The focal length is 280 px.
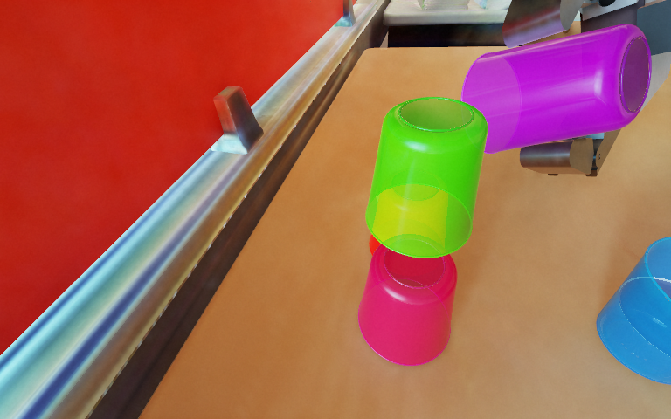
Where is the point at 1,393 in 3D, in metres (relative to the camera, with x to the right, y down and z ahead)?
(-0.215, 0.119, 0.183)

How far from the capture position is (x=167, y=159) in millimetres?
274

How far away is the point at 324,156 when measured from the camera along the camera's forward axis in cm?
43.6

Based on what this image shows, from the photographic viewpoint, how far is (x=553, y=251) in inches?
11.18

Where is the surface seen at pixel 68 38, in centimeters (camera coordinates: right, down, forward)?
(-17.7, -11.3, 18.8)

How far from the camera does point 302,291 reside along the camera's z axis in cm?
27.5

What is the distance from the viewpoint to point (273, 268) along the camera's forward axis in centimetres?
29.7

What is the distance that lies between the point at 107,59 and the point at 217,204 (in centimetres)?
14.5

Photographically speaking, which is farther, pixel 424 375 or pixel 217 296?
pixel 217 296

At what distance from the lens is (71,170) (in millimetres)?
198

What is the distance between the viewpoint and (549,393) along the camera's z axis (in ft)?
0.663

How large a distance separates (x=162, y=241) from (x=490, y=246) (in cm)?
32.6

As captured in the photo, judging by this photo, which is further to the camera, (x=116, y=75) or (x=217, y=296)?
(x=217, y=296)

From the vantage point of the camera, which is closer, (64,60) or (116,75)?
(64,60)

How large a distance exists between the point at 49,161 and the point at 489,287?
35.4 centimetres

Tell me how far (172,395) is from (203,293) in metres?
0.121

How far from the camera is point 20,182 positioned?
0.173 meters
